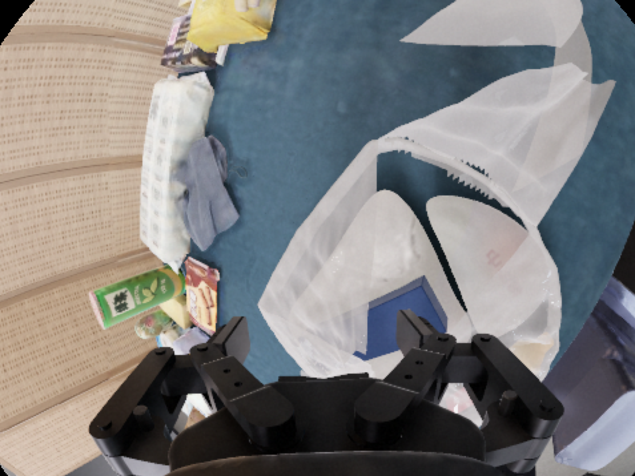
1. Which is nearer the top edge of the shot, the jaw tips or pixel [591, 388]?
the jaw tips
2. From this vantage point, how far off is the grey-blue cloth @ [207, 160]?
14 in
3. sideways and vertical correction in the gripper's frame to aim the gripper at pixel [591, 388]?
16 in right / 7 in down
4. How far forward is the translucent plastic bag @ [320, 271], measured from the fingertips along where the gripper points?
3 in
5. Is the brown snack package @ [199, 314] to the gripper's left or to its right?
left
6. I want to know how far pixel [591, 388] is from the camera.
8 in
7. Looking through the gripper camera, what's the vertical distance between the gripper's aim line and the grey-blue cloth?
6 in up
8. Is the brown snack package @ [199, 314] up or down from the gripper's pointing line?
down
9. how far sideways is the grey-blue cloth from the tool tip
7 in left
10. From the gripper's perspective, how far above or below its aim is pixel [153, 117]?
9 in up
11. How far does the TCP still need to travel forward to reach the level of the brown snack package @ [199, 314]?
12 in
